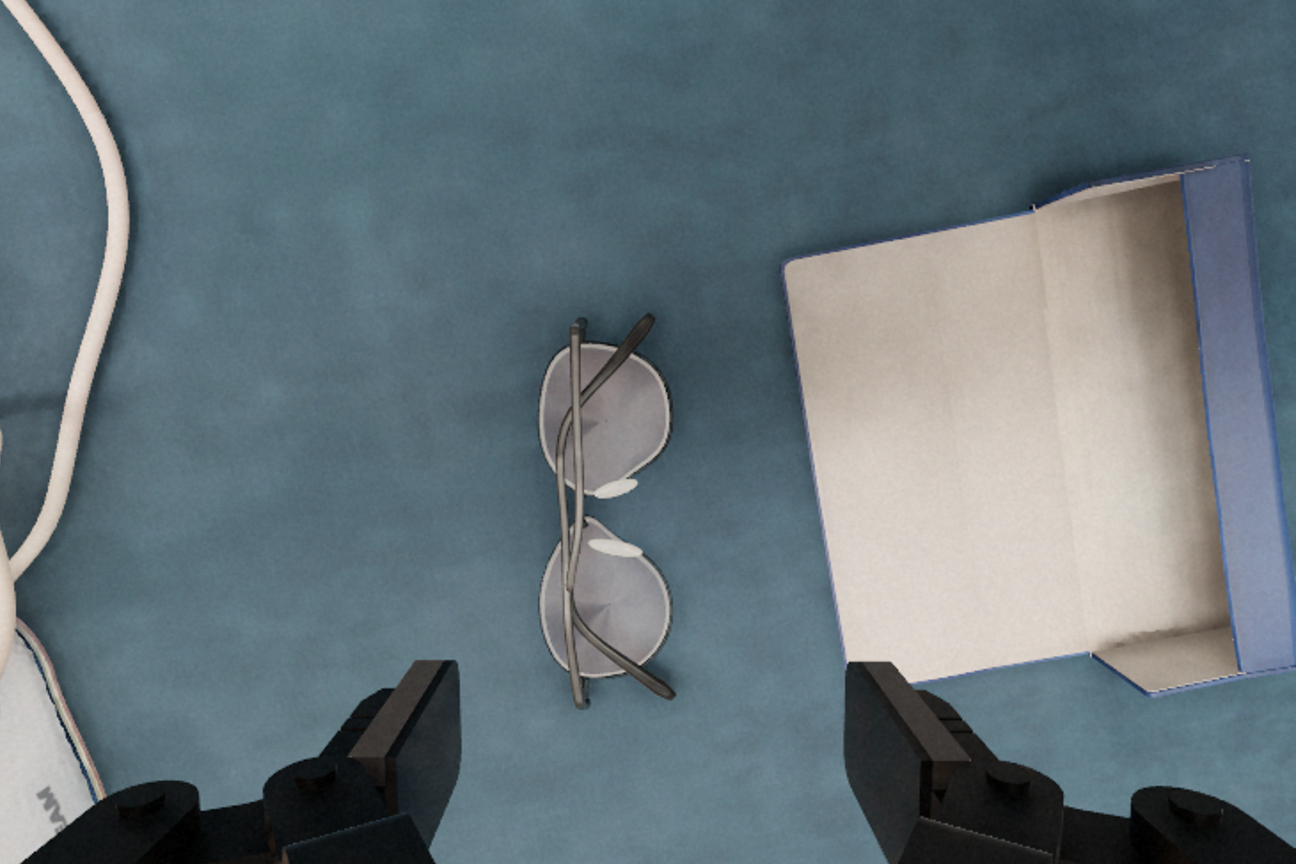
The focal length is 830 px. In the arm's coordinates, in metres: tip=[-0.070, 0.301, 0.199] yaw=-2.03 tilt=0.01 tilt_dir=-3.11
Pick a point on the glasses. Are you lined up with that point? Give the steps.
Glasses: pixel (631, 405)
Where the gripper would land: (641, 520)
Offset right in the picture ≈ -0.003 m
Offset up in the picture ≈ 0.041 m
Picture right, in the arm's axes = (cos(yaw), sin(yaw)) = (cos(-2.03), sin(-2.03)) = (-0.443, -0.896)
Picture up, in the arm's axes = (-sin(yaw), cos(yaw)) = (0.896, -0.443)
Move = offset right × picture right + offset up × picture up = -0.003 × (-0.443, -0.896) + 0.041 × (0.896, -0.443) = (0.038, -0.015) m
New position = tip + move = (-0.070, 0.301) + (0.038, -0.015) = (-0.032, 0.286) m
Length of the move = √(0.038² + (-0.015)²) = 0.041 m
Lined up (within 0.02 m)? 0.041 ≥ 0.02, so no
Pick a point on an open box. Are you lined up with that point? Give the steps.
Open box: pixel (1089, 460)
Where the gripper would land: (641, 520)
Offset right in the picture ≈ 0.155 m
Offset up in the picture ≈ 0.021 m
Picture right, in the arm's axes = (cos(yaw), sin(yaw)) = (cos(-2.03), sin(-2.03)) = (-0.443, -0.896)
Picture up, in the arm's axes = (-sin(yaw), cos(yaw)) = (0.896, -0.443)
Move = offset right × picture right + offset up × picture up = 0.155 × (-0.443, -0.896) + 0.021 × (0.896, -0.443) = (-0.050, -0.148) m
New position = tip + move = (-0.070, 0.301) + (-0.050, -0.148) = (-0.120, 0.153) m
Length of the move = √((-0.050)² + (-0.148)²) = 0.156 m
Lined up (within 0.02 m)? 0.156 ≥ 0.02, so no
